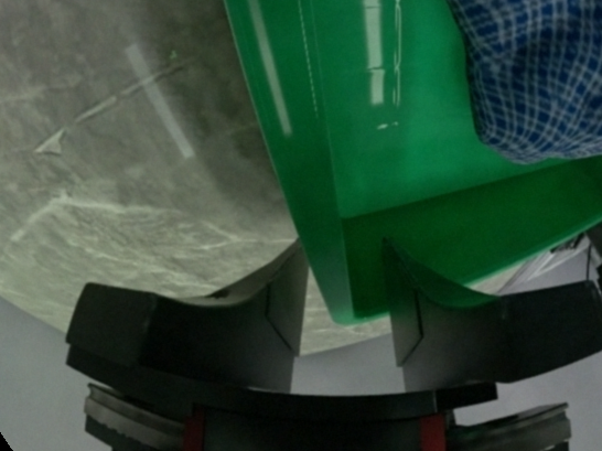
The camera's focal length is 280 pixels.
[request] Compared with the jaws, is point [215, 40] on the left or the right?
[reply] Left
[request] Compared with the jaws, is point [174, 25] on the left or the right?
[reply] Left
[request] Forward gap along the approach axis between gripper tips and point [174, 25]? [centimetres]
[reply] 1.2 centimetres
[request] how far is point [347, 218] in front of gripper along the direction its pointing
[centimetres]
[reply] 2.3 centimetres
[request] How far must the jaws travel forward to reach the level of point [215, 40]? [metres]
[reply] 0.015 metres
